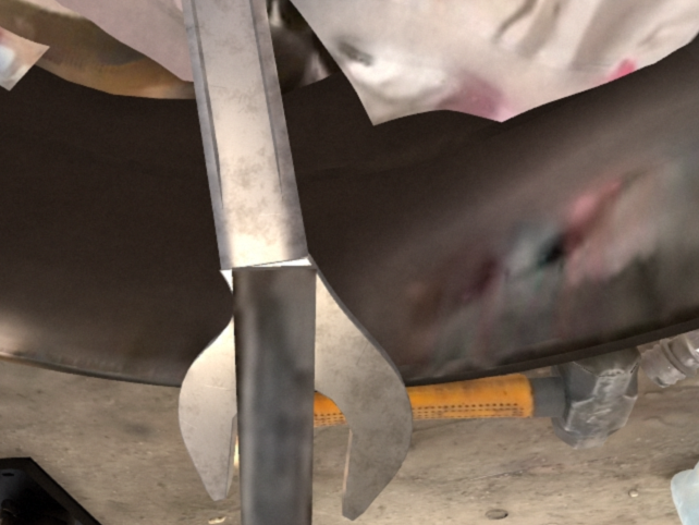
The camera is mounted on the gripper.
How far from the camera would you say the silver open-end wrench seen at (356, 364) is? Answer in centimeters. 12.7 centimeters
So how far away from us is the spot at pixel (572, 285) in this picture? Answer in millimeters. 138 millimeters
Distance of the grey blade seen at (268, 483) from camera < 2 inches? No
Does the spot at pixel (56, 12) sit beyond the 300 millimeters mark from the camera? No
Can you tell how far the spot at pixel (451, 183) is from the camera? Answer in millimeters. 169 millimeters
